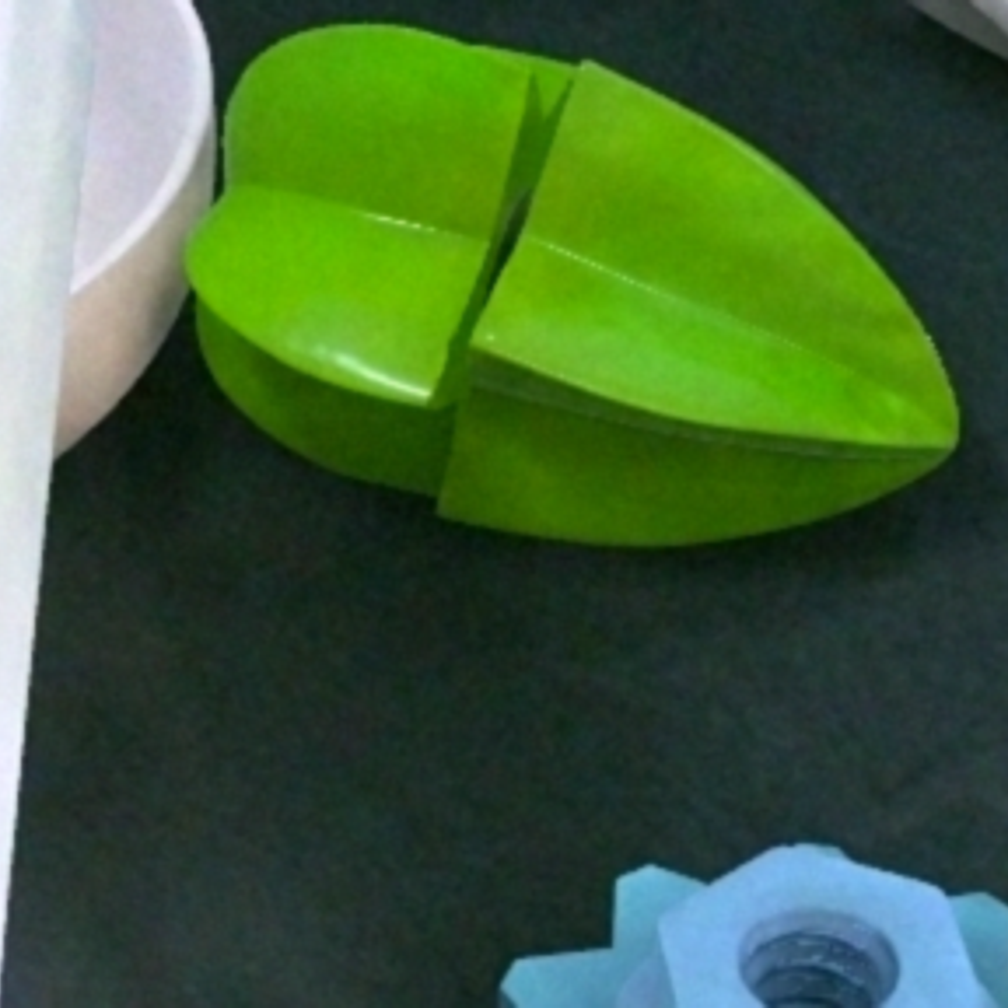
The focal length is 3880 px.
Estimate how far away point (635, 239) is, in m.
0.383
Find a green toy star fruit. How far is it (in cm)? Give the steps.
Position in the image: (659, 313)
Edges: (497, 282), (951, 454)
Size in pixels = √((951 - 497)² + (454 - 282)²) = 485 px
Real size ≈ 4.9 cm
Distance = focal length · real size / size in pixels = 3880 · 4.9 / 485 = 39.2 cm
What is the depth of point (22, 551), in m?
0.245
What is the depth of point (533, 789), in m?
0.373
